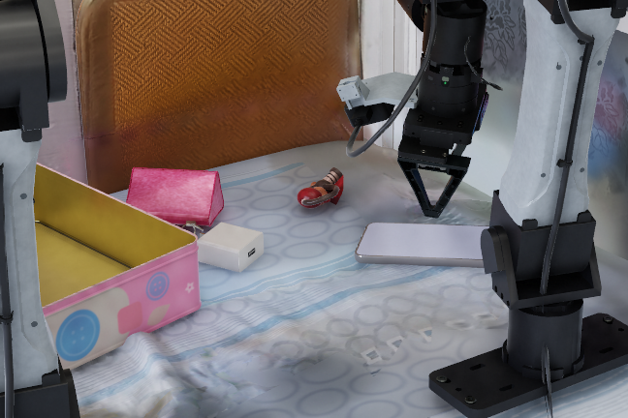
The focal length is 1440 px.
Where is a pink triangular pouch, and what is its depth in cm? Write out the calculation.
Pixel: (201, 201)
Opposite edges: (127, 198), (223, 203)
Size in the image = sqrt((223 - 127)^2 + (203 - 198)^2) = 96 px
True size ≈ 10.4 cm
Distance from the camera = focal length * true size / size in the image = 1440 * 10.4 / 96 = 156.0 cm
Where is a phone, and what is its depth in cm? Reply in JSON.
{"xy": [415, 246], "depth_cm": 145.4}
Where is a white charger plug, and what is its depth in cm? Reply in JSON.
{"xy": [227, 242], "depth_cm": 143.9}
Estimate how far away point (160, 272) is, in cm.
129.7
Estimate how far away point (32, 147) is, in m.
0.849
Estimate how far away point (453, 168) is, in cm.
134.3
